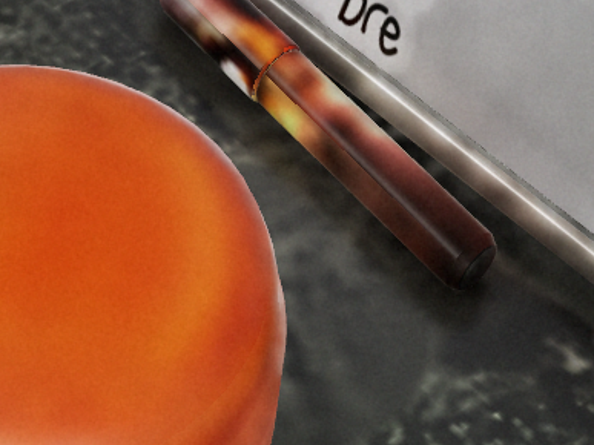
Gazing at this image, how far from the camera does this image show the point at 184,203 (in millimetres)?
319

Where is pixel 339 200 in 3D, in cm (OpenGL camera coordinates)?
(1.0, 0.5, -54.6)

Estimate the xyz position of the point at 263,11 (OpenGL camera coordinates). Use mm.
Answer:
(-8, 50, -568)

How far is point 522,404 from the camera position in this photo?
0.515 m

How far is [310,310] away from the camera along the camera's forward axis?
52.6 cm

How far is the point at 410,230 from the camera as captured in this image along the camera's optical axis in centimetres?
52.8

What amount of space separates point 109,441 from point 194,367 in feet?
0.049

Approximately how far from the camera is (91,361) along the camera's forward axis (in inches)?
11.86

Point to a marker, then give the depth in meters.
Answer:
(415, 195), 0.529 meters

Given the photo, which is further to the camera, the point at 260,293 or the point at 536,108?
the point at 536,108

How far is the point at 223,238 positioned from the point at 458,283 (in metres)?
0.213

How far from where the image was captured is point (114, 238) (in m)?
0.313

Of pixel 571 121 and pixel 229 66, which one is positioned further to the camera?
pixel 229 66

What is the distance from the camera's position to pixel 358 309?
1.729 ft

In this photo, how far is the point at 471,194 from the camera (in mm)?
550

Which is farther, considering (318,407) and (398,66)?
(398,66)

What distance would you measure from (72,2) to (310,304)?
0.104 m

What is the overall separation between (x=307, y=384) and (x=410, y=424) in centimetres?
2.4
